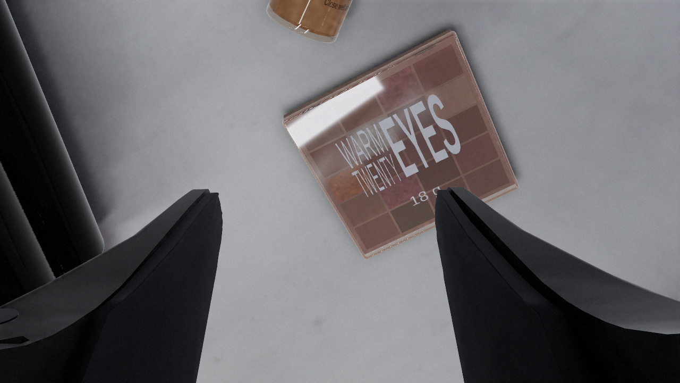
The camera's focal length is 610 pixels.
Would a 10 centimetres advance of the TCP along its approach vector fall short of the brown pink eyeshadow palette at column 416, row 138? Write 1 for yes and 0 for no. 1
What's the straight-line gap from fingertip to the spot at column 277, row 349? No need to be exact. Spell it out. thirty-one centimetres
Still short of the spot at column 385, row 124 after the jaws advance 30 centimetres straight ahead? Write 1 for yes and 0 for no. 0
